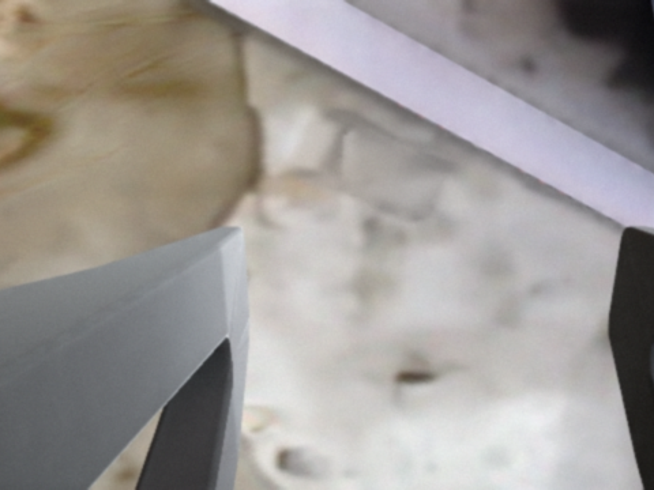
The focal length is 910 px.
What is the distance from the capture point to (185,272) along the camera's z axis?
7.2cm

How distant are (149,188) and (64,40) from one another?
0.154 ft

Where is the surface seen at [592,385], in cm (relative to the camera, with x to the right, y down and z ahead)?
(7.3, 3.9, 24.8)

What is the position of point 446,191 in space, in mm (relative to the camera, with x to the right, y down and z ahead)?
(33, -15, 250)

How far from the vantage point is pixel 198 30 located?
252 mm

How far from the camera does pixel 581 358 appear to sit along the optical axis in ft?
0.81

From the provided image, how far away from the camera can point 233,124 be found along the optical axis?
251 millimetres

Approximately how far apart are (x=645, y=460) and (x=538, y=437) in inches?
6.24

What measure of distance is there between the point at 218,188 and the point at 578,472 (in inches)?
4.95

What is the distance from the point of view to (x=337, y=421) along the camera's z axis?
0.810 ft

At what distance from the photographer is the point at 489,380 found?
0.813 feet

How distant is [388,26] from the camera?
249mm

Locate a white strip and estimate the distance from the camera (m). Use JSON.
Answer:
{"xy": [394, 72], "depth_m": 0.248}

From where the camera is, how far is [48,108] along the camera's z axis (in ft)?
0.82

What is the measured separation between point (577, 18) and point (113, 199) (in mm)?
138
